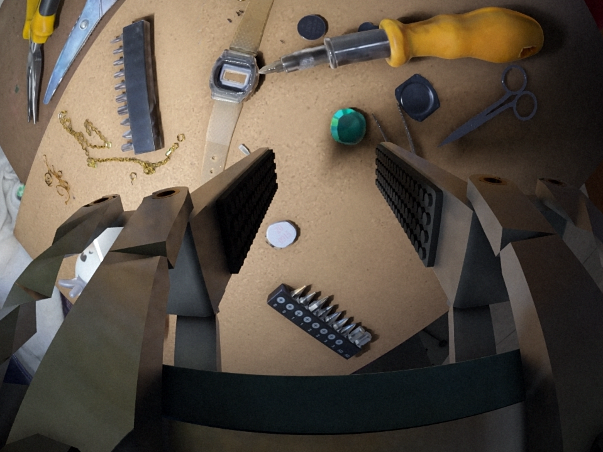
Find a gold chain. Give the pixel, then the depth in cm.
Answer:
[172,149], 16.7 cm

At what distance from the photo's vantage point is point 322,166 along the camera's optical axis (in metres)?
0.172

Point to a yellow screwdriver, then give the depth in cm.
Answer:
(492, 31), 10.7 cm

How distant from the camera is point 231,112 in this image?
0.521ft

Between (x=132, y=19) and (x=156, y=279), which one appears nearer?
(x=156, y=279)

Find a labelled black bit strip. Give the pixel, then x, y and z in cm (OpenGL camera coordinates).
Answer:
[351, 342], at (3.8, -9.1, -21.2)

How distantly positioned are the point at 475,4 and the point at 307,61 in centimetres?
12.5

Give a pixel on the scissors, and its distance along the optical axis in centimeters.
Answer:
(77, 33), 13.8 centimeters

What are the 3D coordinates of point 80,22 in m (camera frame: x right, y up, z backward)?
(-0.165, 0.150, -0.133)

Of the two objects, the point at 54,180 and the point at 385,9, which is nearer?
the point at 385,9

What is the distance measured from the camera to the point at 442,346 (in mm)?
746

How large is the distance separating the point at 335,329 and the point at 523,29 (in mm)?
237

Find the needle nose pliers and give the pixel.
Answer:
(46, 23)

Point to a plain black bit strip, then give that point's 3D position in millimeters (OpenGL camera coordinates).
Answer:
[139, 88], at (-100, 84, -145)

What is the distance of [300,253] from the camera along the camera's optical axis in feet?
0.639

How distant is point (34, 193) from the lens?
18.3cm

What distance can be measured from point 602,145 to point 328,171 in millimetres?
254

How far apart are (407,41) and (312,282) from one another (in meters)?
0.164

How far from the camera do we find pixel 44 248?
205mm

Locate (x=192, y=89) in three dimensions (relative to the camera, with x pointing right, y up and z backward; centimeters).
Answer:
(-6.7, 8.3, -15.6)

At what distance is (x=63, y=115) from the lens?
0.523ft

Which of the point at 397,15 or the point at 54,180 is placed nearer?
the point at 397,15

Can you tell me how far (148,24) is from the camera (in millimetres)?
135
